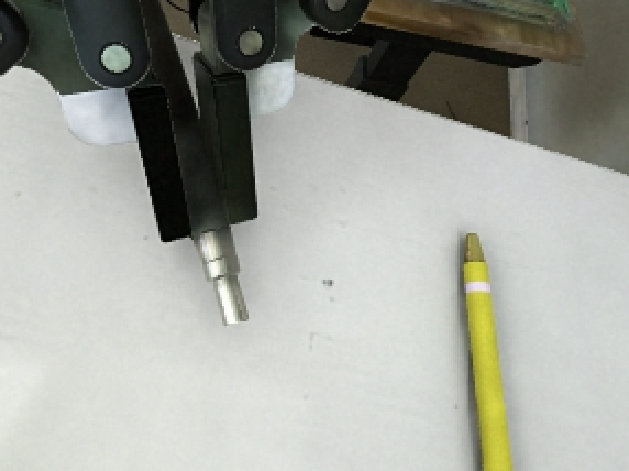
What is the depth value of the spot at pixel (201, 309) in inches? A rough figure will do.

5 inches

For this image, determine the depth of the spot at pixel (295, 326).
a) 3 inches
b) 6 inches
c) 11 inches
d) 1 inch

b

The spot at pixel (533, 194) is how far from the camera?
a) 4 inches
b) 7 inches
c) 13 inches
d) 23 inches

b

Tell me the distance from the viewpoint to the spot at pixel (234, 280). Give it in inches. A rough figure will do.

4 inches

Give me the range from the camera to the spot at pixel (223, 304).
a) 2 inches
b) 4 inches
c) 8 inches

b

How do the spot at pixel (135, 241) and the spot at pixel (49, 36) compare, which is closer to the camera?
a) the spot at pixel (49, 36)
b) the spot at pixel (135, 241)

a

